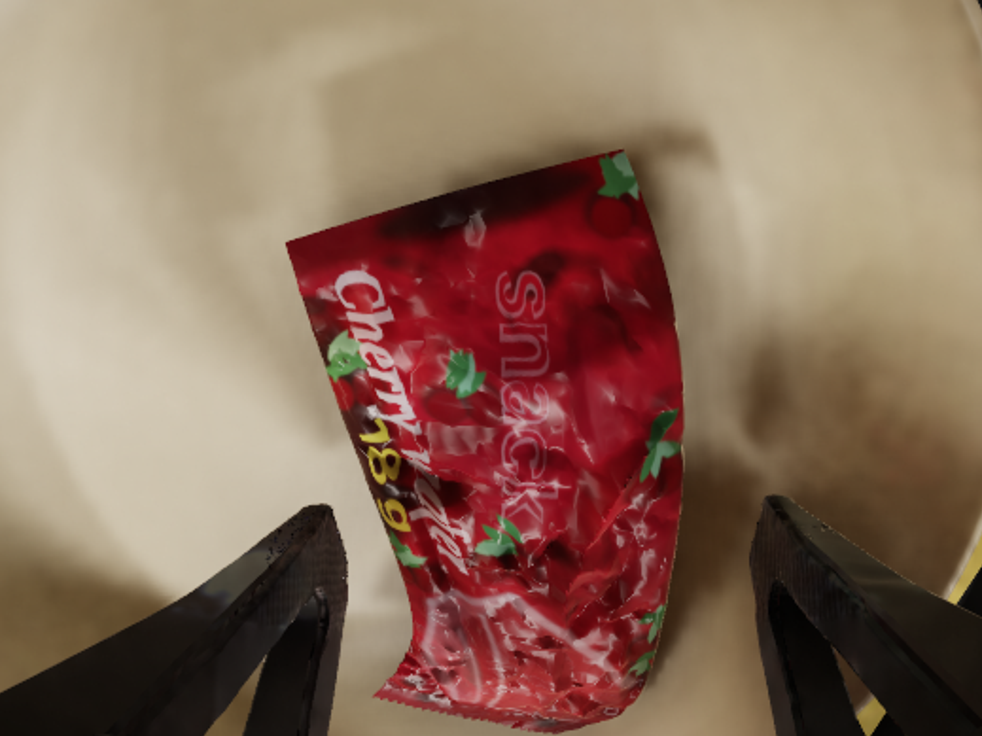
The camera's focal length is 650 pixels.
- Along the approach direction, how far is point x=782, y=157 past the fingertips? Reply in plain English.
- The remaining forward travel before the fingers are even with point x=782, y=157 is 0.014m.
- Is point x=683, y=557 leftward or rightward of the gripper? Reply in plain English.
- To line up with point x=683, y=557, the gripper must shift right.
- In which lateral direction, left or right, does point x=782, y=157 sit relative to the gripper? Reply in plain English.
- For alignment with point x=782, y=157, the direction of travel is right.
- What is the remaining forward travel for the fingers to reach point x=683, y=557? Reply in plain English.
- The forward distance from the fingertips along the gripper's axis to point x=683, y=557 is 0.013m.
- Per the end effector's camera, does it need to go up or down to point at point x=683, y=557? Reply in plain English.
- As shown by the wrist cam, the gripper reaches point x=683, y=557 in aim by moving down.
